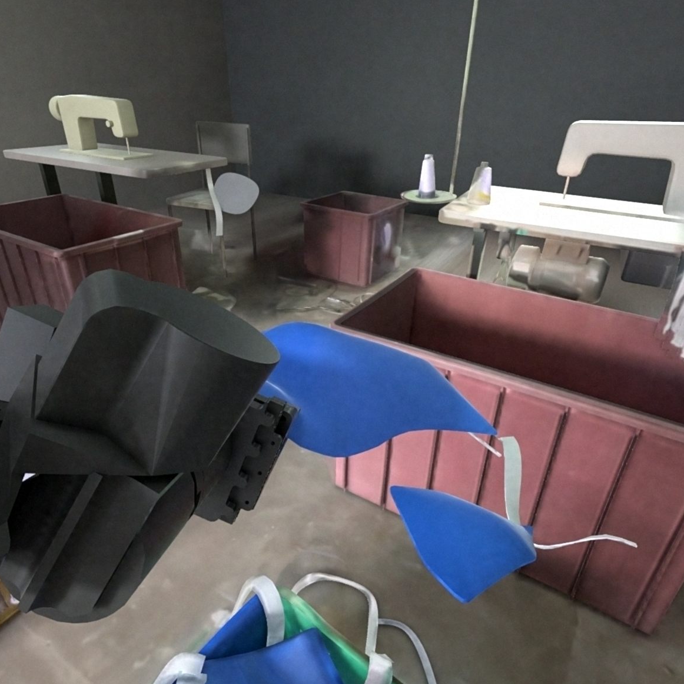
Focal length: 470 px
quick q: the blue fabric at (382,389) farther from cam than the white strap at (372,606)? (yes/no)

No.

From where this photo was taken, how far away is the spot at (374,627)? Use cm. No need to be exact. Just the number.

98

What's farther from the viewpoint: the spot at (344,647) or the spot at (368,357)?

spot at (344,647)

Along the viewing direction, how far away is the spot at (321,348)? Use cm. No need to be exact. Just the number.

44

Tell me how far into the scene the spot at (12,607) sits, measured from the camera. Use cm. No need to be exact. Just the number.

104

Please tell me the depth of the spot at (118,454) as seen from the camera. Use cm. No need to be exact. Just the number.

15

Can you tell how far the spot at (347,377) is from the camera? Use cm. No need to be exact. Just the number.

42

distance the blue fabric at (382,389) and the spot at (374,627)
Use cm. No need to be exact. Just the number.

80

